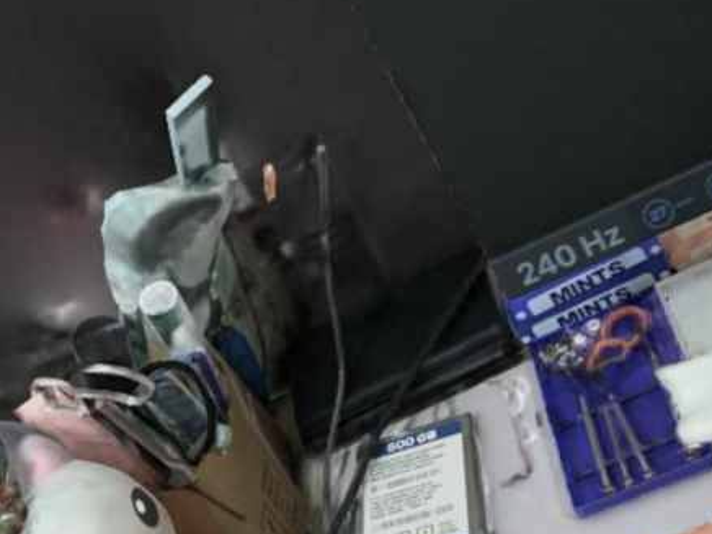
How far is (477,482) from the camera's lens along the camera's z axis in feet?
2.217

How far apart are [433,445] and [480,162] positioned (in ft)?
0.718

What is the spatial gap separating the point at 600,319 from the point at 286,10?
0.780 ft

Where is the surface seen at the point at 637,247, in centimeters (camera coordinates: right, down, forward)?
(14.9, -1.0, 70.5)

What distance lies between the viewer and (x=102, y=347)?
629 mm

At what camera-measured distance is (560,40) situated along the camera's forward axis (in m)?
0.520

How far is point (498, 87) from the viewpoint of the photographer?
0.529 m

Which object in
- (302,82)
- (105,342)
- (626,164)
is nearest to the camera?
(626,164)

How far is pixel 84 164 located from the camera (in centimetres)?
73.6

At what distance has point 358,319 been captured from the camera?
79.0 cm

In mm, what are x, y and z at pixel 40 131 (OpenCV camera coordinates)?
(-177, -76, 720)

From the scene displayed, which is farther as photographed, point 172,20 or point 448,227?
point 448,227

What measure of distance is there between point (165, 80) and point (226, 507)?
233 mm

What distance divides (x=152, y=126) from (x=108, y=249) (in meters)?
0.088

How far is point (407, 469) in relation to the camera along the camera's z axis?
707mm

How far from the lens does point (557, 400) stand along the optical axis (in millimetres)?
698

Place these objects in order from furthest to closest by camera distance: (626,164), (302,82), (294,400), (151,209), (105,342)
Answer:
(294,400) > (302,82) > (151,209) > (105,342) > (626,164)

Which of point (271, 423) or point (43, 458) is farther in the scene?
point (271, 423)

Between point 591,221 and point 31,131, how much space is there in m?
0.333

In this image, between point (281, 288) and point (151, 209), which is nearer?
point (151, 209)

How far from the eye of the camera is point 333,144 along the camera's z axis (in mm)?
748

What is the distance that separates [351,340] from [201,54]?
194 millimetres

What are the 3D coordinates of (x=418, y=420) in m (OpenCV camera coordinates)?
(0.035, 0.087, 0.745)
